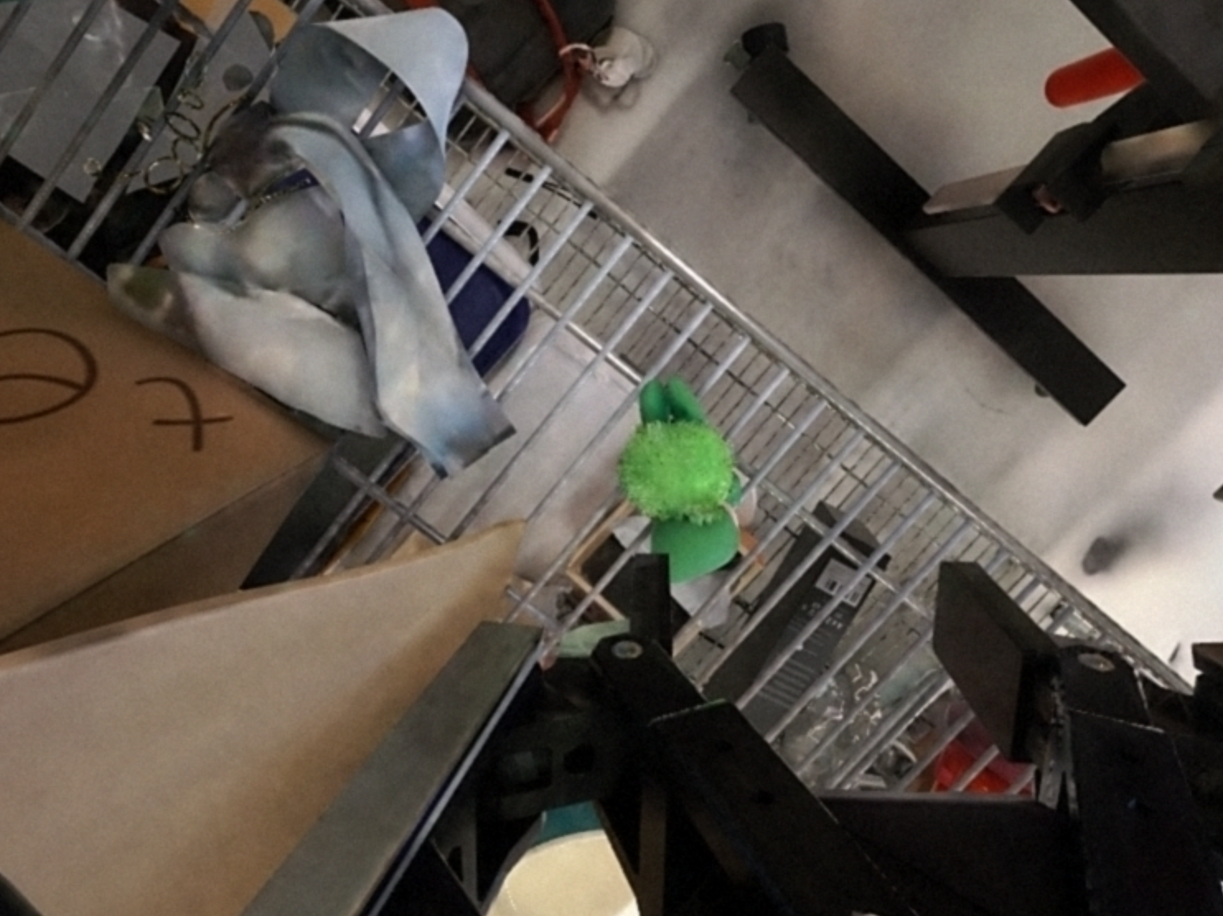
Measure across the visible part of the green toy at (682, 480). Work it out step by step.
Actual size ≈ 7.2 cm
Opposite edges: (641, 392), (722, 564)
Apparent size = √((722 - 641)² + (564 - 392)²) = 190 px
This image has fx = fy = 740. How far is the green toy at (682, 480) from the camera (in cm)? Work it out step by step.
Depth = focal length · actual size / apparent size = 740 · 7.2 / 190 = 28.0 cm
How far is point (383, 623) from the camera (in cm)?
22.4
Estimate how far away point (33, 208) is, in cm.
27.9
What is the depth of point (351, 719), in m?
0.285
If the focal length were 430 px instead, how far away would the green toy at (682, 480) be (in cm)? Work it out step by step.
Depth = focal length · actual size / apparent size = 430 · 7.2 / 190 = 16.3 cm
